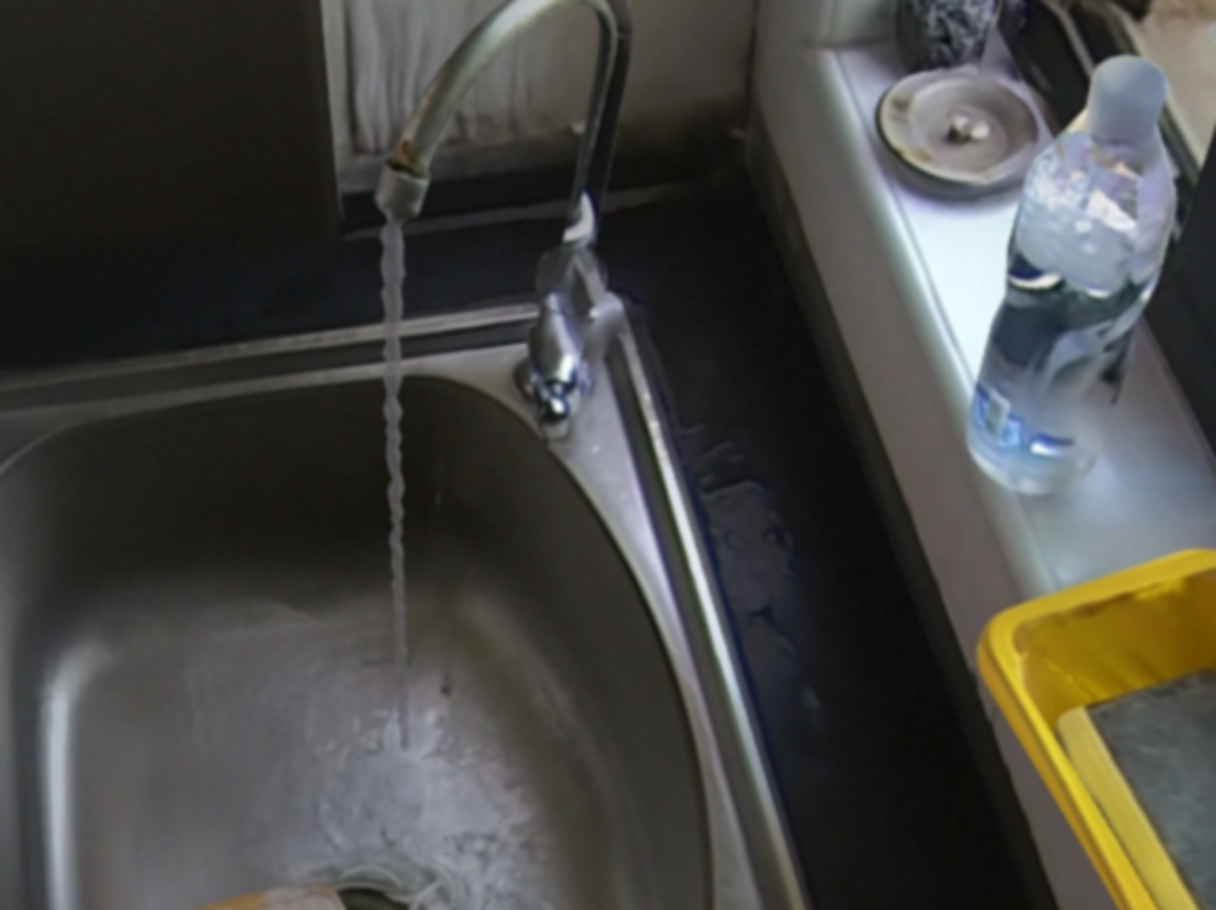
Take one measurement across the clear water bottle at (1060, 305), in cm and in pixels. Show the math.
Real size ≈ 5.6 cm
Edges: (1005, 291), (1135, 325)
Size in pixels = sqrt((1135 - 1005)^2 + (325 - 291)^2) = 134 px
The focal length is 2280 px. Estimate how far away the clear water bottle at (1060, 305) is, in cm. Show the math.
Depth = focal length * real size / size in pixels = 2280 * 5.6 / 134 = 95.3 cm
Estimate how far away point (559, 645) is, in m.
1.34
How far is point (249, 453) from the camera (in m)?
1.29
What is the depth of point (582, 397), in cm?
127.1
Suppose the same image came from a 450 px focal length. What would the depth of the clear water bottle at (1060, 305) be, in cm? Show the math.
Depth = focal length * real size / size in pixels = 450 * 5.6 / 134 = 18.8 cm
